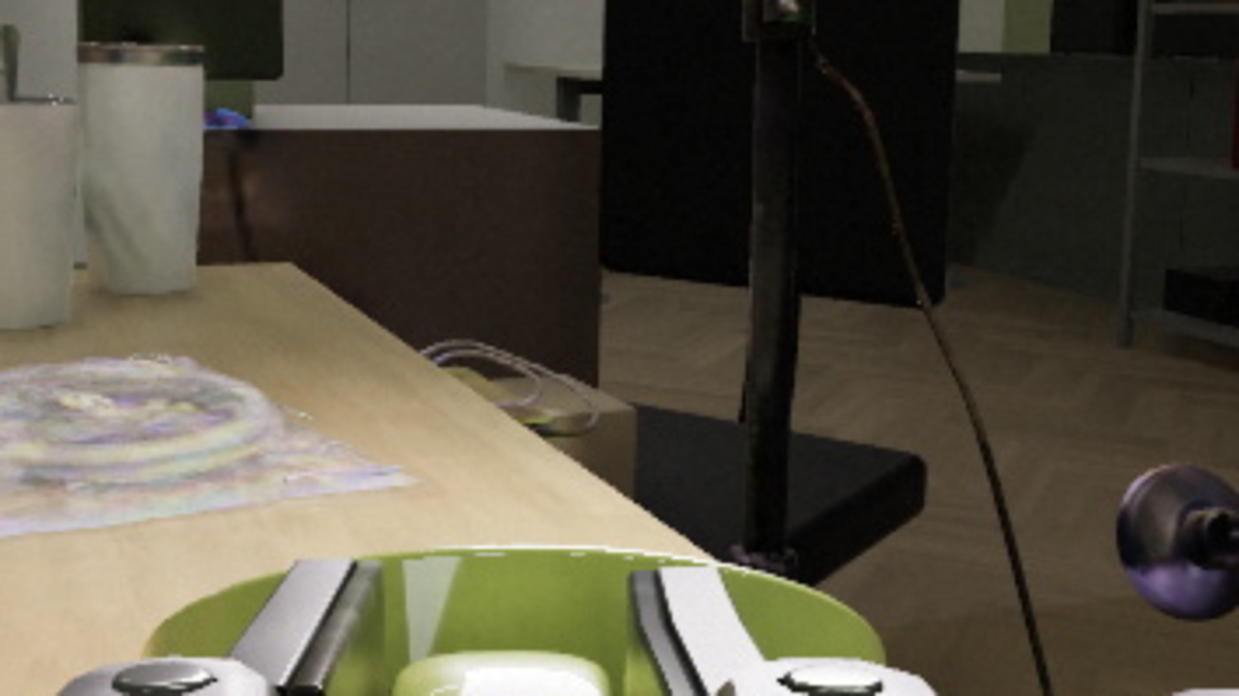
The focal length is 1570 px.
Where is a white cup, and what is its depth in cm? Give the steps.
Pixel: (5, 152)
Edge pixels: (3, 101), (3, 331)
Size in the image = 331 - 101 = 230 px
Real size ≈ 12.8 cm
Distance from the camera = focal length * real size / size in the image = 1570 * 12.8 / 230 = 87.4 cm
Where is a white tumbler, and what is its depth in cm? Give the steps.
Pixel: (131, 194)
Edge pixels: (140, 52), (140, 296)
Size in the image = 296 - 52 = 244 px
Real size ≈ 15.5 cm
Distance from the camera = focal length * real size / size in the image = 1570 * 15.5 / 244 = 99.7 cm
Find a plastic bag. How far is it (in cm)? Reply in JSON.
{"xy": [176, 414], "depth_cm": 62.6}
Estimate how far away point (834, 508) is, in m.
1.464
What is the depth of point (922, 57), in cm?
163.9
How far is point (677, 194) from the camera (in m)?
1.822
